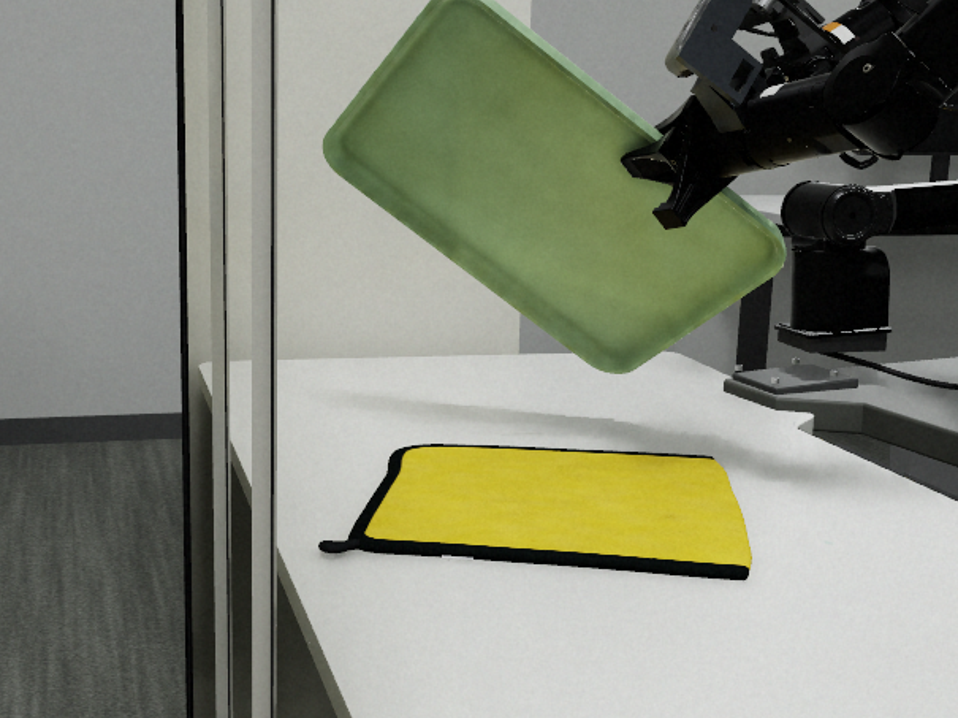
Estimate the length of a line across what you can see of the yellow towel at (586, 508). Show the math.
Physical size ≈ 28.1 cm
Edges: (374, 494), (744, 519)
Size in pixels = sqrt((744 - 374)^2 + (519 - 494)^2) = 371 px
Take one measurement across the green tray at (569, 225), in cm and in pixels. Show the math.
Physical size ≈ 36.4 cm
Edges: (382, 60), (707, 320)
Size in pixels = sqrt((707 - 382)^2 + (320 - 60)^2) = 416 px
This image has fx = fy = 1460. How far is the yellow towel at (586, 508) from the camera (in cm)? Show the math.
Depth = focal length * physical size / size in pixels = 1460 * 28.1 / 371 = 110.6 cm
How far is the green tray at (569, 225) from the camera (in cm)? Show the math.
Depth = focal length * physical size / size in pixels = 1460 * 36.4 / 416 = 127.8 cm
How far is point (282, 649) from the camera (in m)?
1.81
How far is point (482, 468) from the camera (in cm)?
122.4
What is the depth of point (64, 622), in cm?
295.5
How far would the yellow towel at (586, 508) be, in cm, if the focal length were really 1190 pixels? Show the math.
Depth = focal length * physical size / size in pixels = 1190 * 28.1 / 371 = 90.1 cm
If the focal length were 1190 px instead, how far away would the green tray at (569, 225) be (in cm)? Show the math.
Depth = focal length * physical size / size in pixels = 1190 * 36.4 / 416 = 104.1 cm
